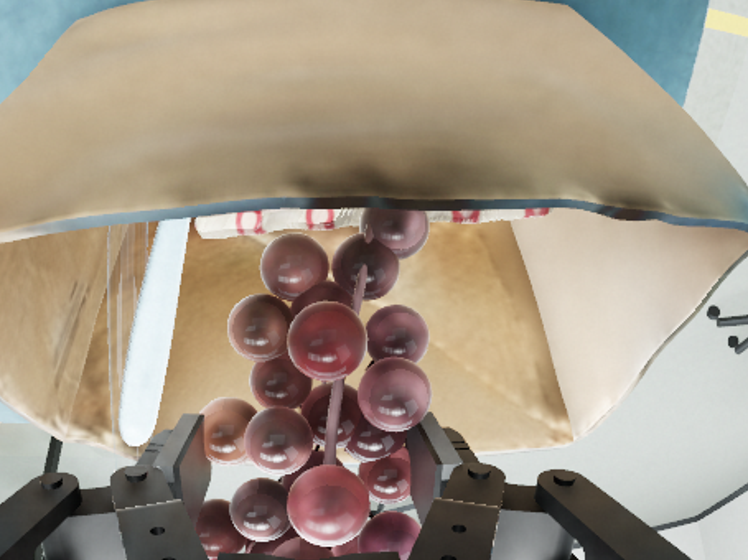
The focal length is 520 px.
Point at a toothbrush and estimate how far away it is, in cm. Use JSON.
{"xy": [137, 404], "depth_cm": 18.9}
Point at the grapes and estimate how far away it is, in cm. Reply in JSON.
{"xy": [328, 493], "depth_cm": 11.2}
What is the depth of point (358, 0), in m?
0.181
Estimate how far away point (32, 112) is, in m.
0.140
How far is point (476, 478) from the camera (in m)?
0.104
